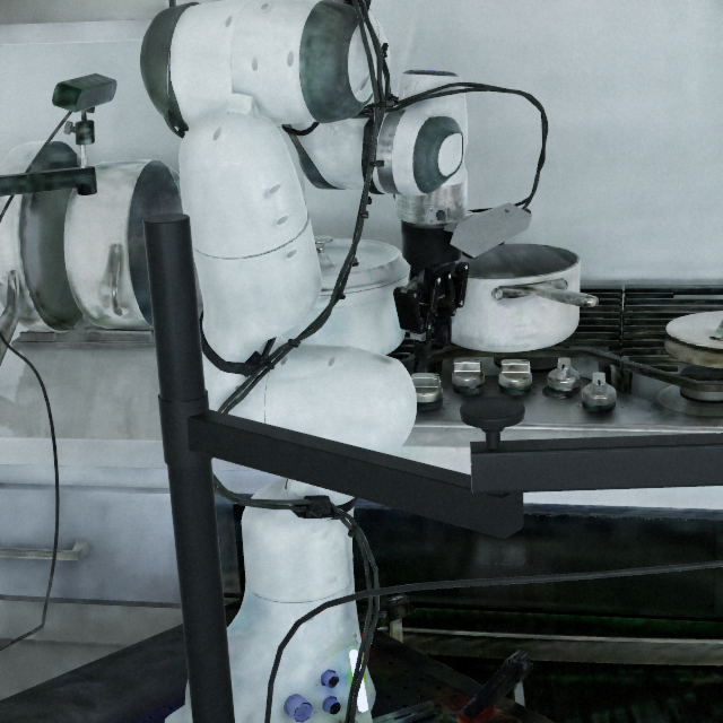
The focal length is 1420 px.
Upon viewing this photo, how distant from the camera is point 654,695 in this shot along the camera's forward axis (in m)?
1.772

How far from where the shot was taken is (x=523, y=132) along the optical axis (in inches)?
87.01

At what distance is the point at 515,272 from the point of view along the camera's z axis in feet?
6.673

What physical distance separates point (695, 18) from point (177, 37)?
111.0 centimetres

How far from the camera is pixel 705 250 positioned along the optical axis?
2211 mm

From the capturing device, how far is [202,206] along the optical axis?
1.213 meters

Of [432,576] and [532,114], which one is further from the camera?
[532,114]

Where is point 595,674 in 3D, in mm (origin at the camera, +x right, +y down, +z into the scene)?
(293, 392, 1779)

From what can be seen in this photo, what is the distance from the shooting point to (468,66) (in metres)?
2.195

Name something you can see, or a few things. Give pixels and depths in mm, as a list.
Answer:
- pan lid [698,325]: 1911 mm
- stove grate [649,303]: 2109 mm

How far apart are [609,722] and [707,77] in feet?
3.168

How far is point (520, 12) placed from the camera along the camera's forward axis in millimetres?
2155

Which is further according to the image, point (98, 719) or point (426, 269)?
point (426, 269)

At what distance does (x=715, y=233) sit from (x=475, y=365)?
1.870 feet

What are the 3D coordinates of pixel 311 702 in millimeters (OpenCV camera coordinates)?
(-50, 336, 1403)

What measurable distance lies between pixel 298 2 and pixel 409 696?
745 millimetres

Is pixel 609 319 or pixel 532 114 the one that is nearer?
pixel 609 319

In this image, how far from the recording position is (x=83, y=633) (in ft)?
6.299
